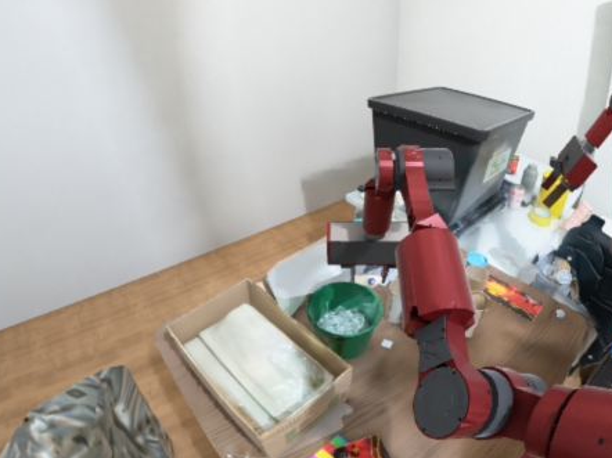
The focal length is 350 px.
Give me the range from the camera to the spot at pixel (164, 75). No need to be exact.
Depth: 5 ft.
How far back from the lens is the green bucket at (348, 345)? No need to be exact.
About 2 ft.
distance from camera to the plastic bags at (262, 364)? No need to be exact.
2 ft, roughly.
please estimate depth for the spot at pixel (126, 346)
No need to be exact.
Approximately 5 ft.
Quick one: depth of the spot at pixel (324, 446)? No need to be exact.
2 ft or so.
